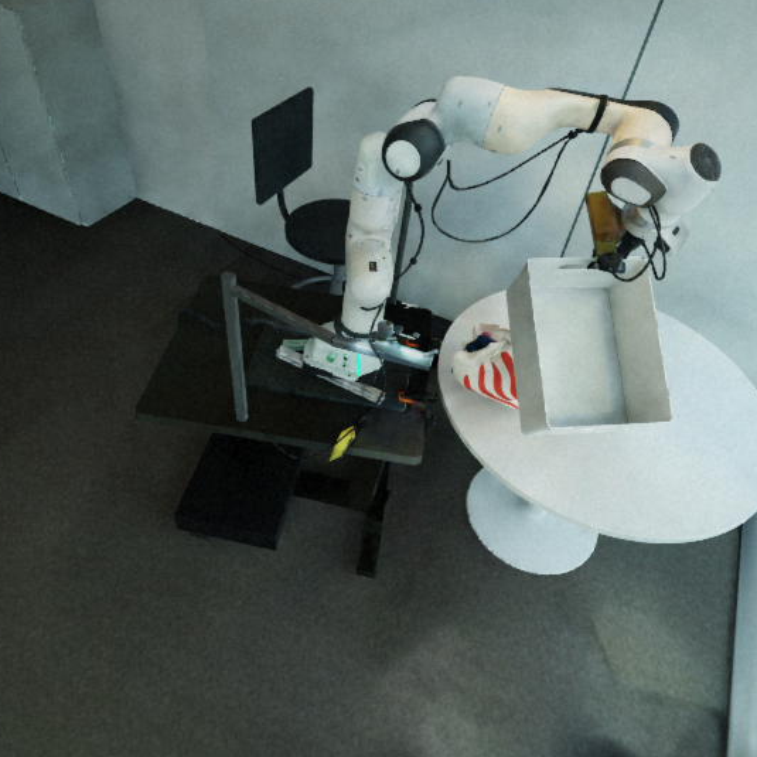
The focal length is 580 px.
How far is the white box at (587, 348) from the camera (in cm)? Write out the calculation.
Actual size ≈ 38.6 cm
Opposite edges: (578, 257), (597, 432)
Apparent size = √((597 − 578)² + (432 − 257)²) = 176 px
Distance from the camera = focal length × actual size ÷ apparent size = 580 × 38.6 ÷ 176 = 127.2 cm
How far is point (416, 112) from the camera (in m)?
1.099
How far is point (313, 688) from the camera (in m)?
1.808
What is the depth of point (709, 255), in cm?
225.2
